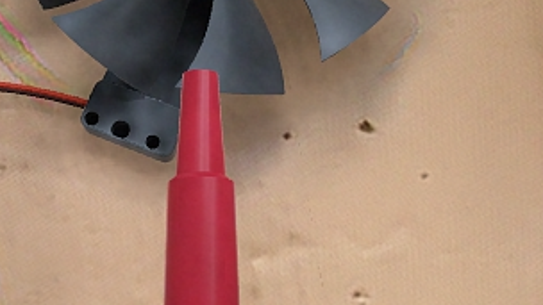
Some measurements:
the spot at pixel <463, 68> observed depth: 22 cm
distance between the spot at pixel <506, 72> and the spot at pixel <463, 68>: 1 cm
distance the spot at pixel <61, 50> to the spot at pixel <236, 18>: 4 cm
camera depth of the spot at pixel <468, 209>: 21 cm
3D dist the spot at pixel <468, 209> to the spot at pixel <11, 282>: 10 cm
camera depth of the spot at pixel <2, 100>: 21 cm
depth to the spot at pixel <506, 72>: 22 cm
